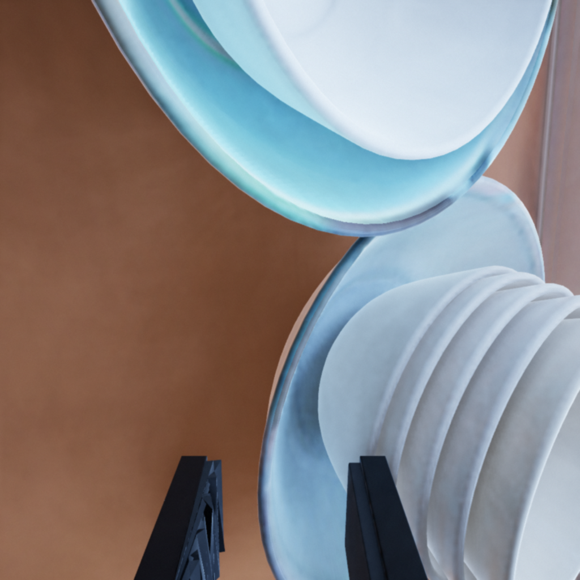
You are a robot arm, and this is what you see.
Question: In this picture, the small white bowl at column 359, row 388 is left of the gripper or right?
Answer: right

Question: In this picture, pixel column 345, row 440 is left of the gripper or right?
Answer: right

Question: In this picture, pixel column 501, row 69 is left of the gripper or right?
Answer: right

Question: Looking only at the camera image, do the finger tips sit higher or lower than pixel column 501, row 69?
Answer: lower

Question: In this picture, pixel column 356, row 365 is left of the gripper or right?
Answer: right

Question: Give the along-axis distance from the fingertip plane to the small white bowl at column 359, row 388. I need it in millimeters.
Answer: 29 millimeters

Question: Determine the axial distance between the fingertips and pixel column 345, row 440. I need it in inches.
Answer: 1.1 inches

